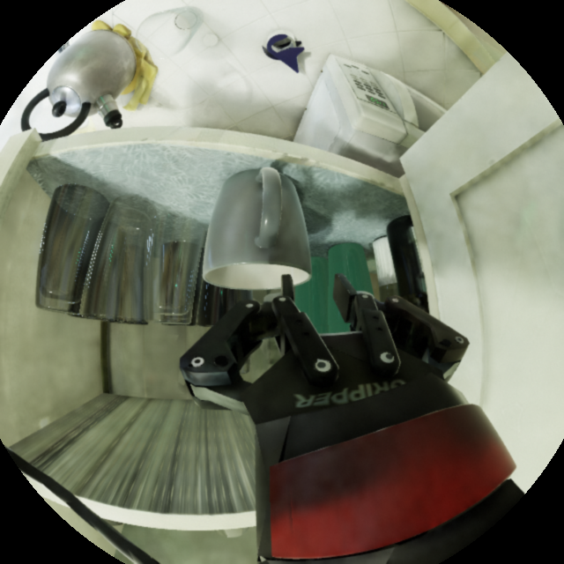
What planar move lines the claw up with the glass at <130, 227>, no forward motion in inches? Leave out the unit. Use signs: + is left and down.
[7.0, -1.9]
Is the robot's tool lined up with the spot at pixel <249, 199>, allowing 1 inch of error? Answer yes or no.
no
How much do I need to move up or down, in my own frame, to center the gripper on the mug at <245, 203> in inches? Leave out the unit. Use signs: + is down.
-2.4
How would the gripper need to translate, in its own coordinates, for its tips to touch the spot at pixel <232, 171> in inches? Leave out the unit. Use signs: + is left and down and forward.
[2.7, -3.6, 2.4]
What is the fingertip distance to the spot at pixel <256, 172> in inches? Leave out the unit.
4.4
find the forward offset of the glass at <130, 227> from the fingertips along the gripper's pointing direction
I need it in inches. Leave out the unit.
1.7
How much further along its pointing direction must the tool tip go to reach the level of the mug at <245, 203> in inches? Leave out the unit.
0.9
